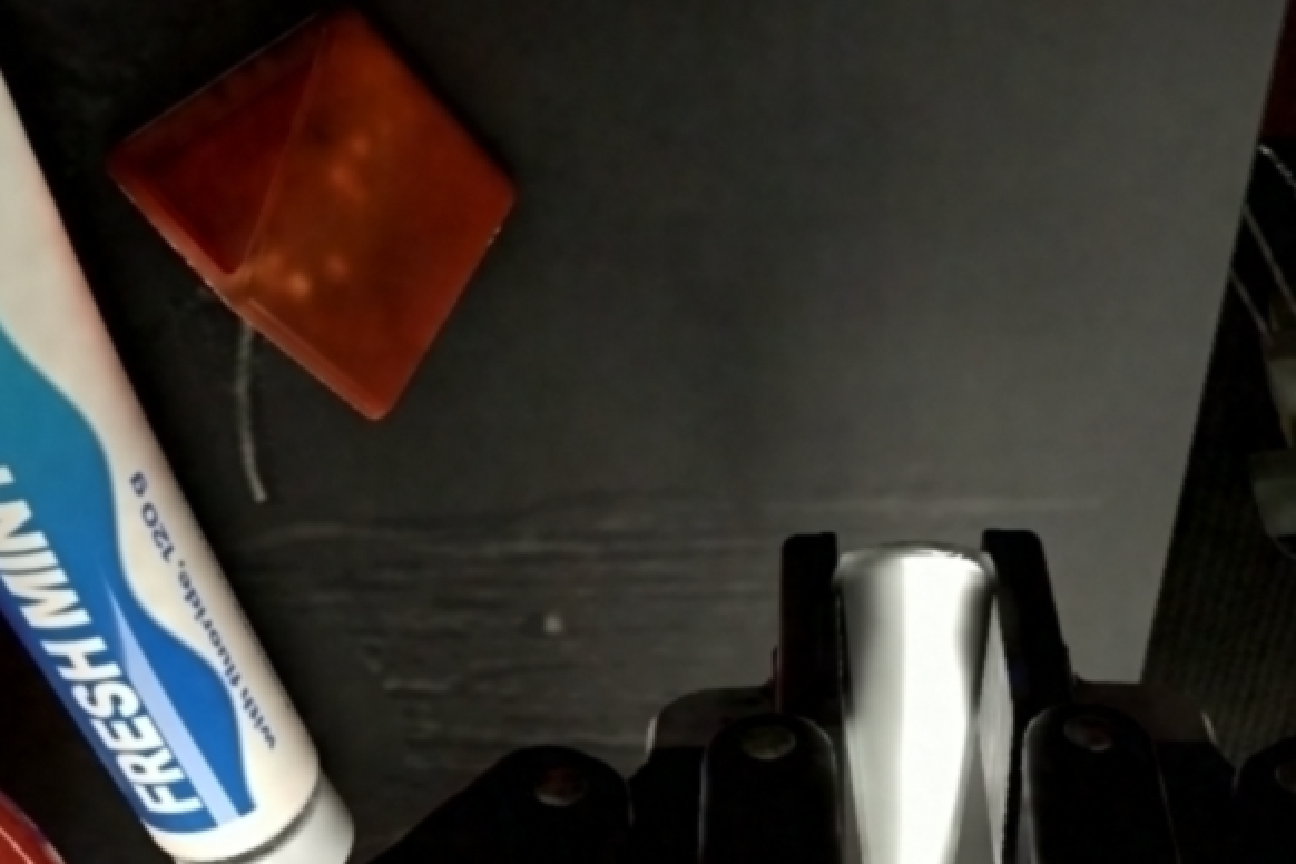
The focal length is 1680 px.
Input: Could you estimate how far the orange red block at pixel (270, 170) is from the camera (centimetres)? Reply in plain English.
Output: The distance from the camera to the orange red block at pixel (270, 170) is 23.3 cm.
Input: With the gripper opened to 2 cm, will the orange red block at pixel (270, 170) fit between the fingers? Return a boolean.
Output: false
